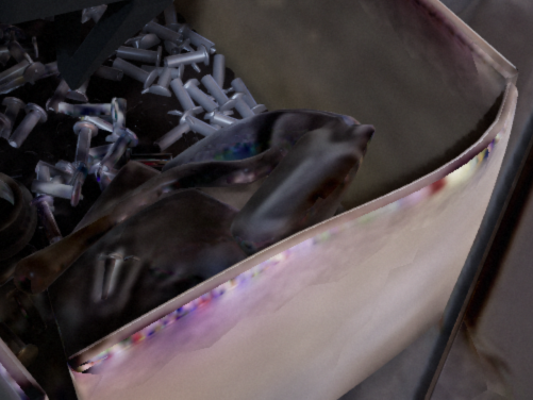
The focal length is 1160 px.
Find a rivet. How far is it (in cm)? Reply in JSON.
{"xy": [107, 107], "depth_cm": 56.7}
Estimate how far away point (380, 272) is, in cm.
41.3
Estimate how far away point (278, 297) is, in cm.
37.7
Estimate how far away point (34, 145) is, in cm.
56.3
